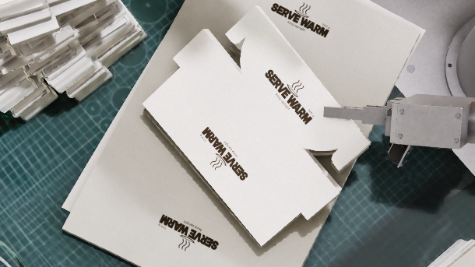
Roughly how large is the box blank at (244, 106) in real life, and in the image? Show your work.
True span ~ 24.1 cm
Edge pixels: (190, 41), (325, 204)
Span in pixels = sqrt((325 - 190)**2 + (204 - 41)**2) = 212 px
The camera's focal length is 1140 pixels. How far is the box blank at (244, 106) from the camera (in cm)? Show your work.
Depth = focal length * true span / span in pixels = 1140 * 24.1 / 212 = 129.6 cm
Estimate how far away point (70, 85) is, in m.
1.290
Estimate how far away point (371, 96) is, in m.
1.380
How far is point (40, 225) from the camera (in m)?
1.359
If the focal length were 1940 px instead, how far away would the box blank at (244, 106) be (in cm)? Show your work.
Depth = focal length * true span / span in pixels = 1940 * 24.1 / 212 = 220.5 cm
